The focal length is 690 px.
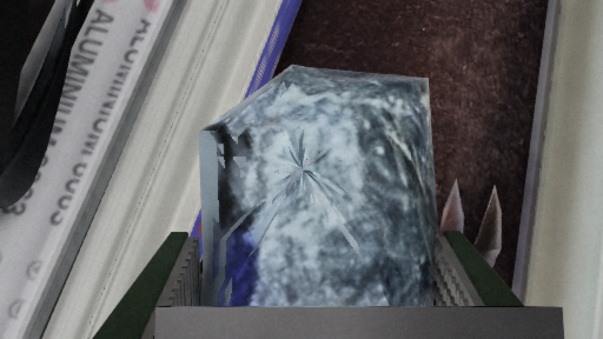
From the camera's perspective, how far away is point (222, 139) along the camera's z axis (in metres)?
0.19

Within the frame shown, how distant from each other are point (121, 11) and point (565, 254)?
262 mm

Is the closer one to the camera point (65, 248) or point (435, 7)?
point (65, 248)

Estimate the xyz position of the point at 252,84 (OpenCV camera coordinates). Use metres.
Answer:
(-0.024, -0.043, 0.345)

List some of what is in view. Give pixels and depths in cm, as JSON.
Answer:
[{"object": "tin snips", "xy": [494, 219], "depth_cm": 35.0}]

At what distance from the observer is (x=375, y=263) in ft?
0.55

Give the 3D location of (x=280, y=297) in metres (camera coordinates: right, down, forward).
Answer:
(-0.005, 0.031, 0.169)

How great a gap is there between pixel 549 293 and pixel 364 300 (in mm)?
220

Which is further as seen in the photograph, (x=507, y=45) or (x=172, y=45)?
(x=507, y=45)

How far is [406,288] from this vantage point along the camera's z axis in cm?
17.2

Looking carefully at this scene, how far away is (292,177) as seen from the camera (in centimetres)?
17.3

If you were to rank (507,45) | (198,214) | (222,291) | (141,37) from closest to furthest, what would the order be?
(222,291), (198,214), (141,37), (507,45)

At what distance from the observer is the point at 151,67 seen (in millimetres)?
359

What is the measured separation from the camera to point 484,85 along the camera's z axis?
1.312 ft

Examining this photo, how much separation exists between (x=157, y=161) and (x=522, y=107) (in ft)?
0.69

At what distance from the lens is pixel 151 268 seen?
158mm

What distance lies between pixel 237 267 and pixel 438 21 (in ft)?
0.93

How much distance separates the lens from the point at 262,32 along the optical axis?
355mm
